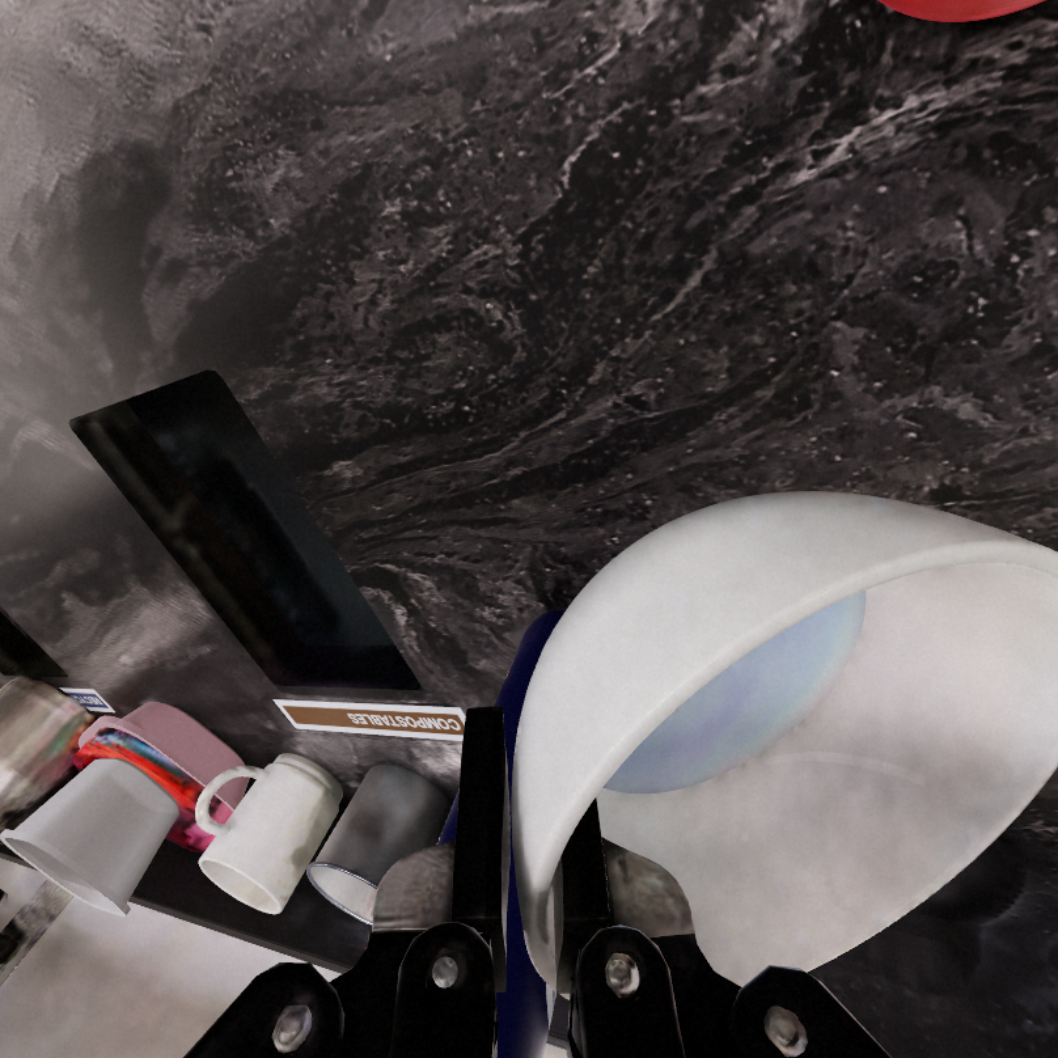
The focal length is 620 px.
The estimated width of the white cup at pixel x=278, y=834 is 4.1in.
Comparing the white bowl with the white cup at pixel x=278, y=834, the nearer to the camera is the white bowl.
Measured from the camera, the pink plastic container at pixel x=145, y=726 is 21.2in away.
